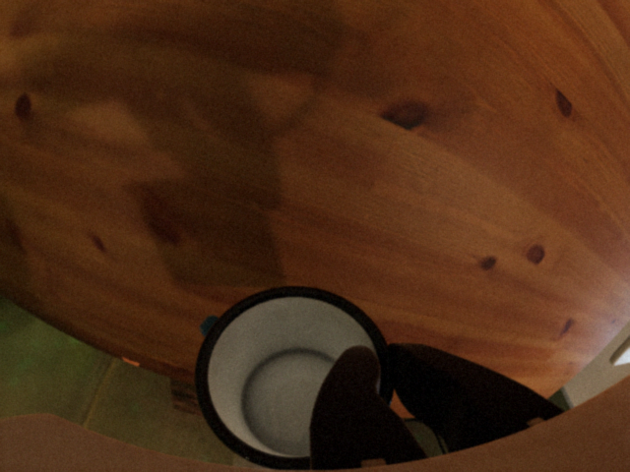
Where along the depth axis is the spot at (335, 403), counting from the camera in cm?
Answer:
About 6.9 centimetres.
From the camera, how far is the spot at (445, 203) in cm?
Answer:
About 19.6 centimetres.
Tell me the distance from the camera to the spot at (317, 236). Use cm.
Answer:
About 20.9 centimetres.
how far away is the spot at (176, 365) from the camera in this shot
Use cm.
Answer:
About 30.5 centimetres.
Which of the spot at (565, 399) and the spot at (542, 230) is at the greater distance from the camera?
Answer:
The spot at (565, 399).
